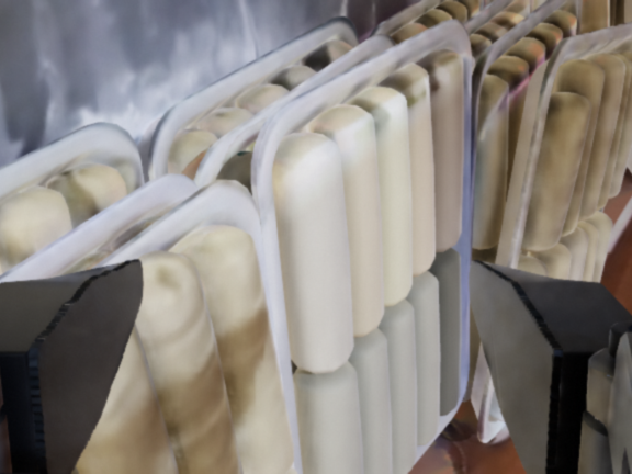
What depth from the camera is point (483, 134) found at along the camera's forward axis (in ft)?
1.32

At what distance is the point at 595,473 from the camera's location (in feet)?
0.32

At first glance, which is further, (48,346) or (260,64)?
(260,64)

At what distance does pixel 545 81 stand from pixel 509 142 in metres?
0.05

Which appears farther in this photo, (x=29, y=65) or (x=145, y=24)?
(x=145, y=24)

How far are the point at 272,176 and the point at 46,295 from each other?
0.543 feet

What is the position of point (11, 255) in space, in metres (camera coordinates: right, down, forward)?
(-0.086, 0.005, 0.256)

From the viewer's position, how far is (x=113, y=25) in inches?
11.83

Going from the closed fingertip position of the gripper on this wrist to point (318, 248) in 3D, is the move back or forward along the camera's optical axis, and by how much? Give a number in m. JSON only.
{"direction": "forward", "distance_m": 0.125}

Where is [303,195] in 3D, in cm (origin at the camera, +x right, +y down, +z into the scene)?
(-0.4, -1.3, 27.9)

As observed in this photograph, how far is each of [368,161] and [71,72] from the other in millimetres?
100

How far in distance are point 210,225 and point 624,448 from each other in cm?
18.4

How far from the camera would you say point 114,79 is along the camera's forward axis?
30.6 cm

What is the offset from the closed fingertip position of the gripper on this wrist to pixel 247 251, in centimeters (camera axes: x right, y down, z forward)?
(-1.6, -0.3, 7.3)

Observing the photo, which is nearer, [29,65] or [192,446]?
[192,446]

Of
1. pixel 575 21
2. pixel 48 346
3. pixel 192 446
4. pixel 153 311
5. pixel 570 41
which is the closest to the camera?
pixel 48 346

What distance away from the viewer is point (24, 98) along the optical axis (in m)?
0.28

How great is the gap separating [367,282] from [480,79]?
0.12 meters

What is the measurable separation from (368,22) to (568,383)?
0.37 metres

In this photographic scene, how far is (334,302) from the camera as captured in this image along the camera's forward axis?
29.9 cm

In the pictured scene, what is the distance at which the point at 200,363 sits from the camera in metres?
0.22

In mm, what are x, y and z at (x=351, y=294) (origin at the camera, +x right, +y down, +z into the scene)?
(13, 20, 320)

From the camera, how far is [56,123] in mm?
288

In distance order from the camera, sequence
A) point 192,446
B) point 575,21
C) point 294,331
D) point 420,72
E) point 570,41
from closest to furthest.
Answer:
point 192,446 < point 294,331 < point 420,72 < point 570,41 < point 575,21

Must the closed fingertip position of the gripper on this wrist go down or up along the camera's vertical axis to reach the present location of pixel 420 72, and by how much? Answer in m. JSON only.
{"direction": "up", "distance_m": 0.068}

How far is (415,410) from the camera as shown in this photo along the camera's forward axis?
1.249ft

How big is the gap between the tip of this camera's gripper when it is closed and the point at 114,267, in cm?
3.4
